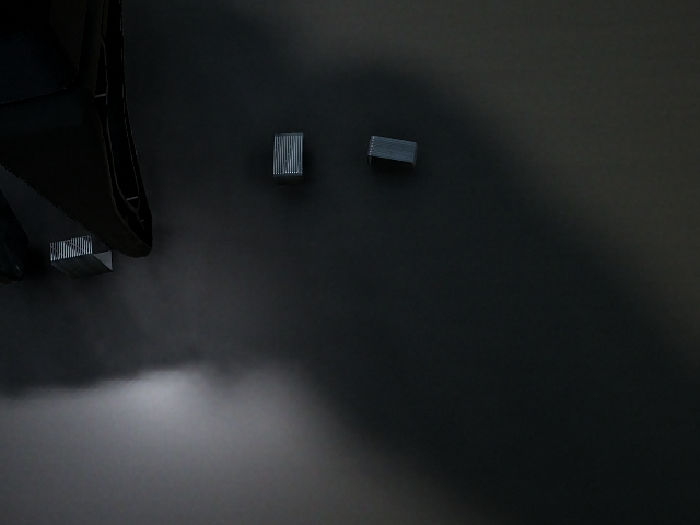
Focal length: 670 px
Compute the norm of the vector from pixel (532, 91) to pixel (459, 149). (Unit: centimetres) Reply in plain English.
The distance of pixel (532, 91) from pixel (459, 149) is about 2.6 cm.
How far back from the lens is pixel (550, 420)? (Unit: centimetres) Reply in plain English.
In this image, the depth of pixel (550, 420) is roughly 15.3 cm.
How far off is pixel (532, 91) from whoever took this picture? (Unit: centimetres) Reply in plain English.
Seen from the camera, pixel (532, 91) lies at a depth of 17.9 cm.
please estimate depth for pixel (448, 435)
(Unit: centimetres) Reply in plain English.
Pixel (448, 435) has a depth from the camera of 15.3 cm.
Estimate how far from the lens pixel (120, 426) is. (Unit: centimetres) Reply in plain English.
The estimated depth of pixel (120, 426) from the camera is 16.0 cm.
Estimate how far pixel (604, 280) lies from pixel (120, 426) in the physical scene. (Unit: centimetres) Reply in plain English.
In the real scene, pixel (120, 426) and pixel (604, 280) are separated by 12.1 cm, point to point.
